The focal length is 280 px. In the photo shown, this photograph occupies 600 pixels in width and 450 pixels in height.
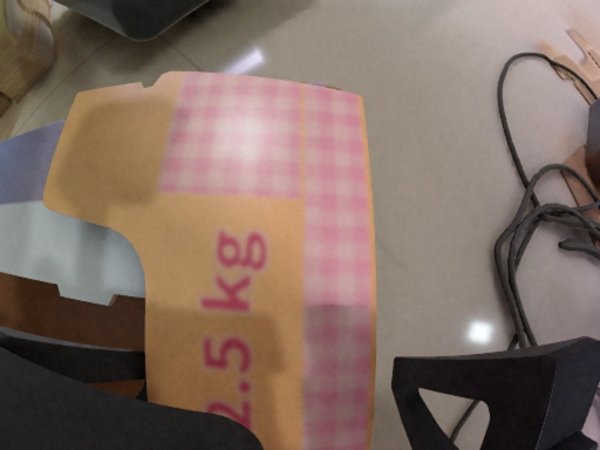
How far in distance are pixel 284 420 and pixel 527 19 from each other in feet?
1.869

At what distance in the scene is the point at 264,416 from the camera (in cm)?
7.5

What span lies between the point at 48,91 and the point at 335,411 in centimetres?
45.8

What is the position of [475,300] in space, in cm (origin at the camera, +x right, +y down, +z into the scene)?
(12.6, 5.4, 17.2)

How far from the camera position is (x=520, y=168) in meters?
0.190

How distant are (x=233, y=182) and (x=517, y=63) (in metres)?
0.362

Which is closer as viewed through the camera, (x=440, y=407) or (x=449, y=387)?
(x=449, y=387)

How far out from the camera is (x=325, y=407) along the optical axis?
7.7cm

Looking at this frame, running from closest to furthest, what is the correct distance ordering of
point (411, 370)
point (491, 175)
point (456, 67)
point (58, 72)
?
1. point (411, 370)
2. point (491, 175)
3. point (456, 67)
4. point (58, 72)

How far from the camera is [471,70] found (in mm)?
225

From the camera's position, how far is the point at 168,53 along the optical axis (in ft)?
0.790

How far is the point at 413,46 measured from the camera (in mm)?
232

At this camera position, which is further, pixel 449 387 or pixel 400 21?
pixel 400 21

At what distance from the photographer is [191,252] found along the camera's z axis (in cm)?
8.5

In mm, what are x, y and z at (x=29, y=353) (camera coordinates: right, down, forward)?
(-55, 26, 35)

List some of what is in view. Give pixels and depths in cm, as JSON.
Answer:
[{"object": "black cables", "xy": [517, 309], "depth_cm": 15.6}, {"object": "flattened cardboard box", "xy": [578, 155], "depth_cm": 19.6}]

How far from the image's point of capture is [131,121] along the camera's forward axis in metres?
0.094
